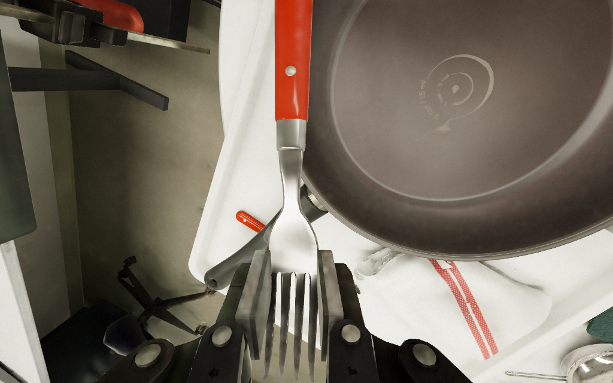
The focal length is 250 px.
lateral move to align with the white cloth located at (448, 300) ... right 0.166 m
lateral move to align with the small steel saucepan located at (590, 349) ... right 0.346 m
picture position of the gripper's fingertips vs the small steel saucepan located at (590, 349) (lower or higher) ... higher
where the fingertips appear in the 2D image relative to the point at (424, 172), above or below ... below
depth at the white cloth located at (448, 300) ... 0.278 m
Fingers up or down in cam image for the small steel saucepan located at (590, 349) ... down
